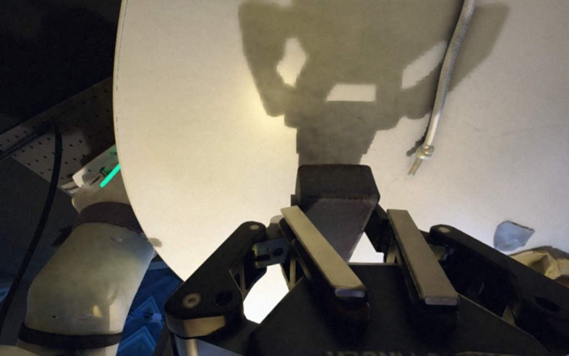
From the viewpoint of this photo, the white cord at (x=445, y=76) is 0.144 m away.
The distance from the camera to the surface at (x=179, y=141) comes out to 0.190 m.
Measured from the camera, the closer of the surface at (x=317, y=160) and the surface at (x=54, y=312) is the surface at (x=317, y=160).
